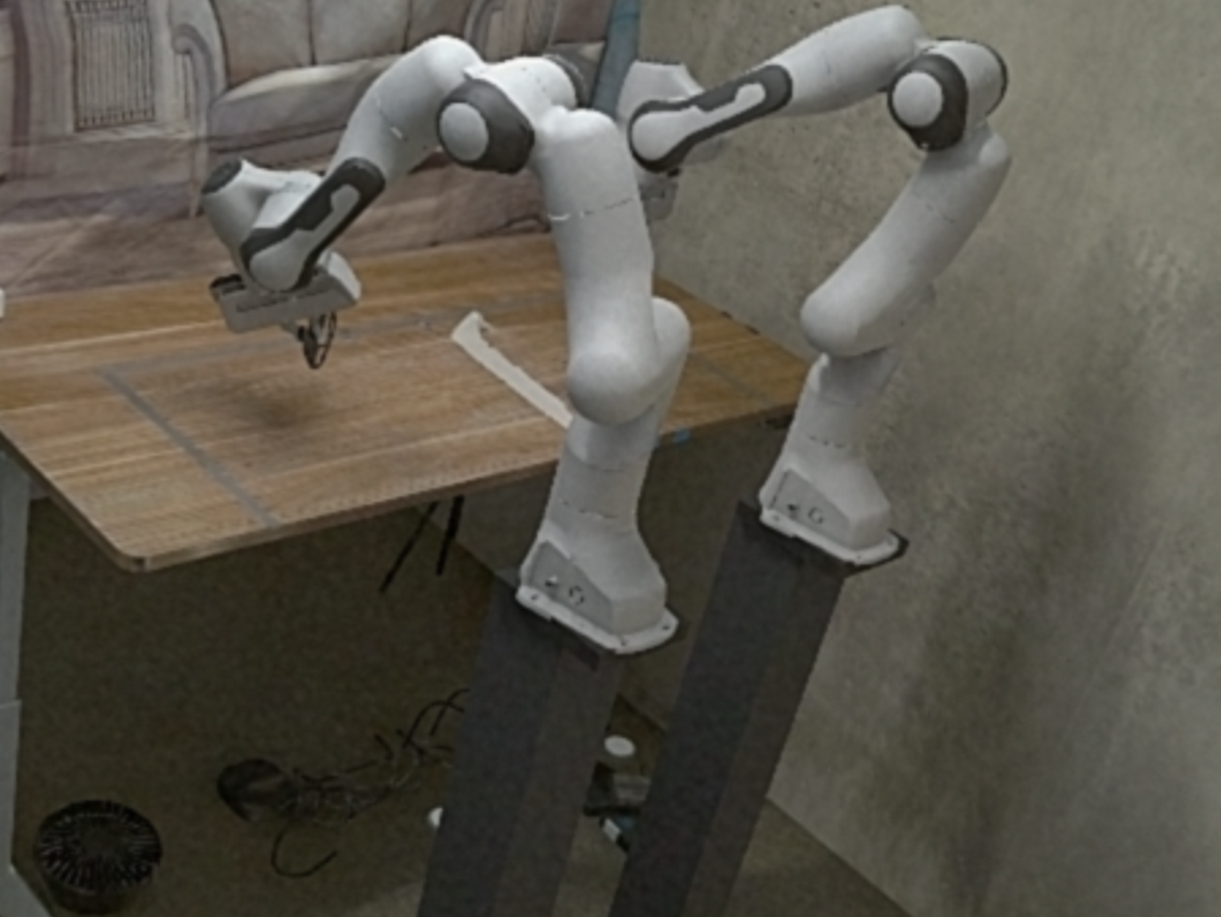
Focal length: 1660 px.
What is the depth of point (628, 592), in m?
2.085
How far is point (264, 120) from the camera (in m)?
2.718
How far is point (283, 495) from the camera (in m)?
2.281
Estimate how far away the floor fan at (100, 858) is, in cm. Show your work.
True size ≈ 20.5 cm
Opposite edges: (32, 858), (160, 858)
Size in pixels = 160 - 32 = 128 px
Depth = focal length · true size / size in pixels = 1660 · 20.5 / 128 = 265.9 cm
